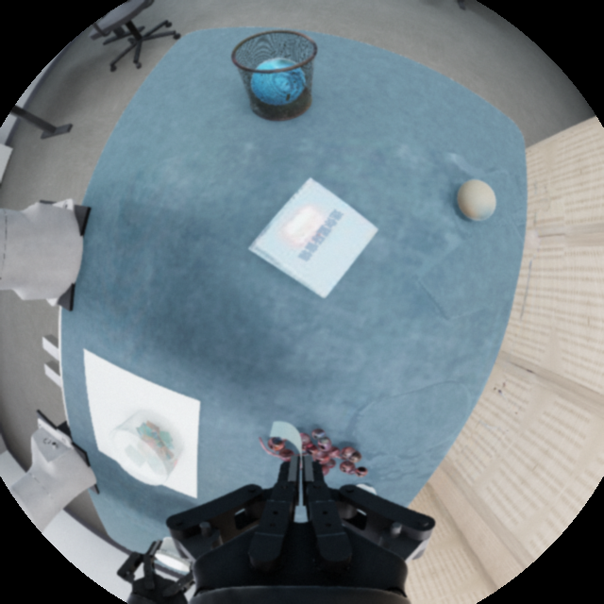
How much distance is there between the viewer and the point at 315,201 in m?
0.179

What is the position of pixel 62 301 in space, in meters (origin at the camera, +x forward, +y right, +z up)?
(0.259, -0.399, 0.001)

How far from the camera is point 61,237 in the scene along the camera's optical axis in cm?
21.6

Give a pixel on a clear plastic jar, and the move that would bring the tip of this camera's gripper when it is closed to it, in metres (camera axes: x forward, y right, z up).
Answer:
(157,426), offset (0.112, -0.198, -0.048)

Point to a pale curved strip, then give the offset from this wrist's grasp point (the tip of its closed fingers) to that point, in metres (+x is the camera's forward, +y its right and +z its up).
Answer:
(287, 427), offset (0.005, -0.009, 0.035)

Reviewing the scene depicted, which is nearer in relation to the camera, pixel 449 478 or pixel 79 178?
pixel 449 478

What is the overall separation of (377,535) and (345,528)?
24 mm

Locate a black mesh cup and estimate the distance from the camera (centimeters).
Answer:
(300, 110), 23.6 centimeters

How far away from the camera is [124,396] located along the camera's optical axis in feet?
0.916

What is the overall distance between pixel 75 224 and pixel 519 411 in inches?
51.64

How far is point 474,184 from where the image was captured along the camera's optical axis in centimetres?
21.4

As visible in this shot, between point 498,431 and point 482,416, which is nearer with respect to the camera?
point 498,431

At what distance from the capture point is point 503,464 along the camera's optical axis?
0.485m

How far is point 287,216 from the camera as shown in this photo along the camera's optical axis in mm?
181

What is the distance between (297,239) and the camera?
18.2cm

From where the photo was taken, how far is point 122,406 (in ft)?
0.923

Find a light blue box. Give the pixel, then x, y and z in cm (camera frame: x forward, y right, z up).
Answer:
[308, 230], at (18.2, 0.5, 5.6)

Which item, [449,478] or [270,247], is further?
[449,478]

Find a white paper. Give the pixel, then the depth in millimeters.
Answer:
[116,396], 280 millimeters

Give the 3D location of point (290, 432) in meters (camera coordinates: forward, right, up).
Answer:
(0.147, -0.008, -0.089)

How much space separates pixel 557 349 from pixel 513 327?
233 millimetres

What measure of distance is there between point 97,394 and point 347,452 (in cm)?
40.6
